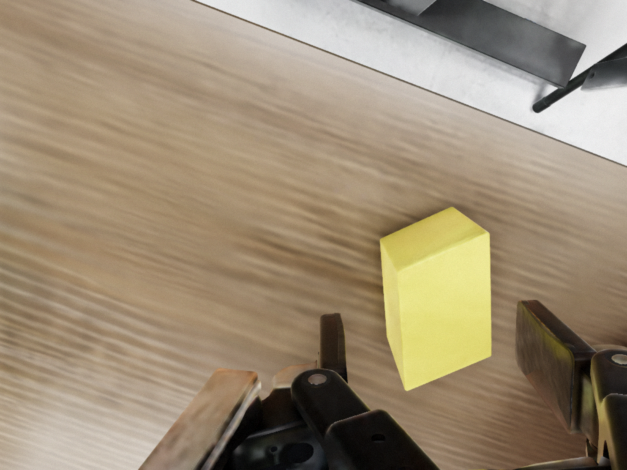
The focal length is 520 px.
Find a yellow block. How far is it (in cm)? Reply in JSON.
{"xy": [423, 339], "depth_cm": 15.3}
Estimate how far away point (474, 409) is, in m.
0.203
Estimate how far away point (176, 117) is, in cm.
17.5
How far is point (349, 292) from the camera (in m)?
0.191
